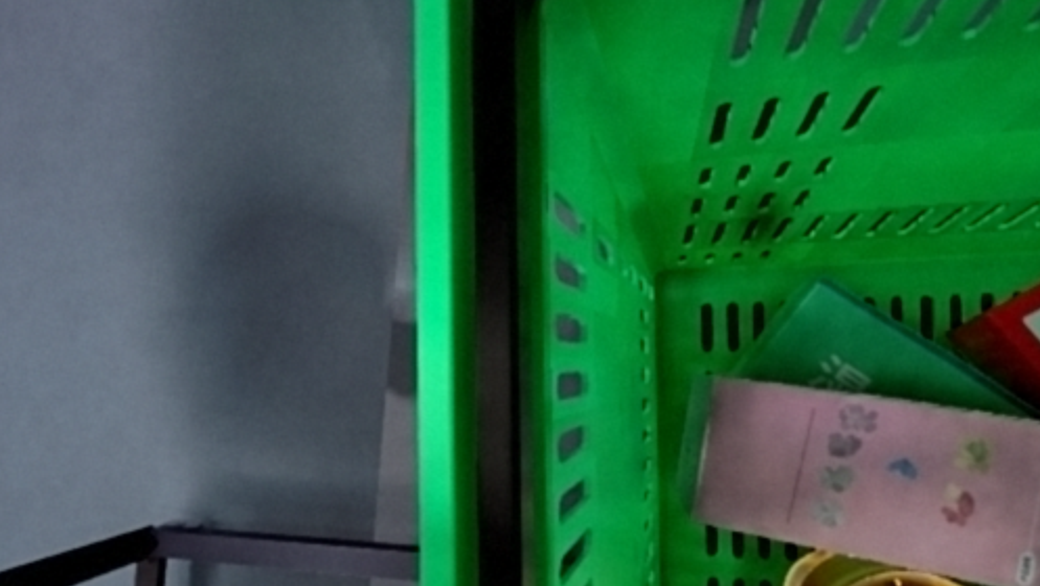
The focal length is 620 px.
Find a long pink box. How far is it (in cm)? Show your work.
Position in the image: (1005, 494)
Endpoints: (908, 567), (936, 404)
Span in pixels = √((936 − 908)² + (567 − 404)²) = 165 px
Physical span ≈ 5.1 cm
Depth = focal length × physical span / span in pixels = 620 × 5.1 / 165 = 19.2 cm
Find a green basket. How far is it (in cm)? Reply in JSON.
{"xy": [549, 9], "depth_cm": 12.3}
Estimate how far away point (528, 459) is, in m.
0.111
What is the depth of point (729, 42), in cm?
13.7
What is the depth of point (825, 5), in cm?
12.6
